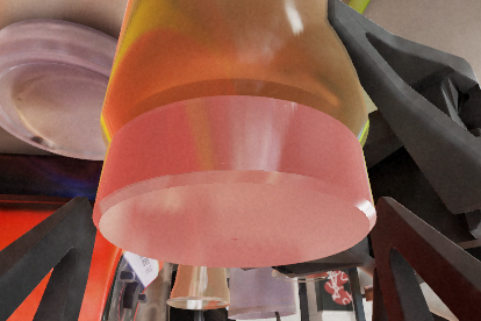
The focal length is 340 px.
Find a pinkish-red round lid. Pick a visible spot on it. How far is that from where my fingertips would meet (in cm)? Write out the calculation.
Where the fingertips would meet: pixel (233, 209), depth ≈ 10.8 cm
Pinkish-red round lid: pixel (316, 197), depth ≈ 7.5 cm
Forward = object depth - fingertip depth = 7.5 - 10.8 = -3.3 cm
Right of the fingertips ≈ 1.8 cm
Down from the fingertips ≈ -0.7 cm
Total distance = √(forward² + right² + down²) = √((-3.3)² + 1.8² + (-0.7)²) = 3.8 cm
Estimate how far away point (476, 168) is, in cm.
10.3
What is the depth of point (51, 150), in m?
0.290
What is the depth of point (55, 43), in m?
0.199
